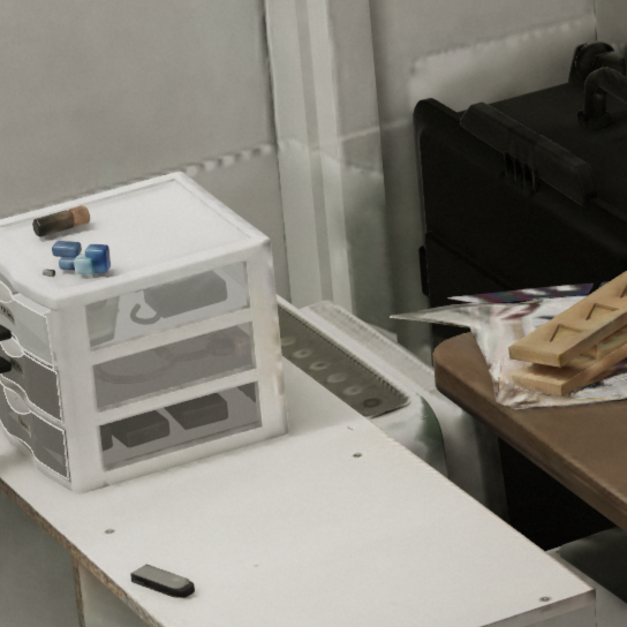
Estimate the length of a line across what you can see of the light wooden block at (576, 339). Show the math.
Physical size ≈ 6.7 cm
Edges: (559, 313), (598, 374)
Size in the image = √((598 − 559)² + (374 − 313)²) = 72 px
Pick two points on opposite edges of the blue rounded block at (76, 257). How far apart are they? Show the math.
Physical size ≈ 4.9 cm
Edges: (53, 255), (110, 261)
Size in the image = √((110 − 53)² + (261 − 255)²) = 57 px
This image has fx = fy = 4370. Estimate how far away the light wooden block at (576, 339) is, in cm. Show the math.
Depth = focal length × physical size / size in the image = 4370 × 6.7 / 72 = 406.7 cm
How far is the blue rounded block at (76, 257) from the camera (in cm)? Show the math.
Depth = focal length × physical size / size in the image = 4370 × 4.9 / 57 = 375.7 cm
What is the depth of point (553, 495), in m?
4.668
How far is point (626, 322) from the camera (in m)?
3.824
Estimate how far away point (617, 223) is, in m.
4.433
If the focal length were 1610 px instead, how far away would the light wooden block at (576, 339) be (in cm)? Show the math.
Depth = focal length × physical size / size in the image = 1610 × 6.7 / 72 = 149.8 cm
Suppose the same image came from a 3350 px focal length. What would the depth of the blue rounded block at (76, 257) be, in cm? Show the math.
Depth = focal length × physical size / size in the image = 3350 × 4.9 / 57 = 288.0 cm
